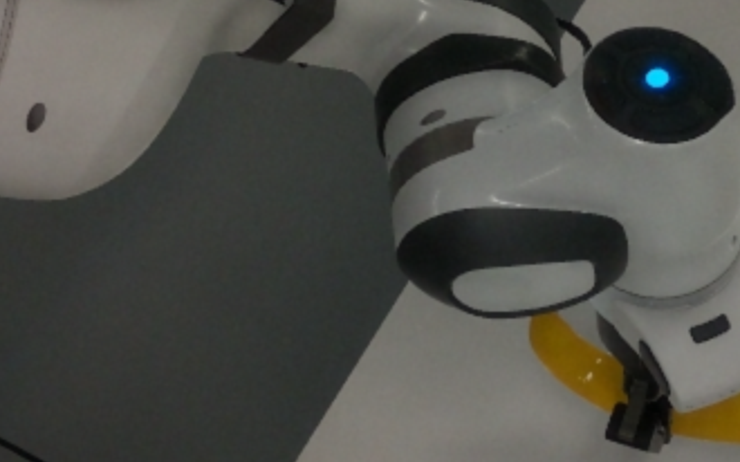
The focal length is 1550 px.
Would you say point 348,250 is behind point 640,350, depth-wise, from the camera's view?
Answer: Yes
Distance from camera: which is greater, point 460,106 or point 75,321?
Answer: Point 75,321 is more distant.
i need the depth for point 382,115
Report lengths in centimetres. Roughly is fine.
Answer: I'd say 79 cm.
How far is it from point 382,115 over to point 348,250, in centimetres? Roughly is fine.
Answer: 130 cm or so.
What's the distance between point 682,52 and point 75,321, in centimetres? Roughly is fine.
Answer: approx 150 cm
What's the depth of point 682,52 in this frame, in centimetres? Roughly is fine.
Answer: Maybe 71 cm.
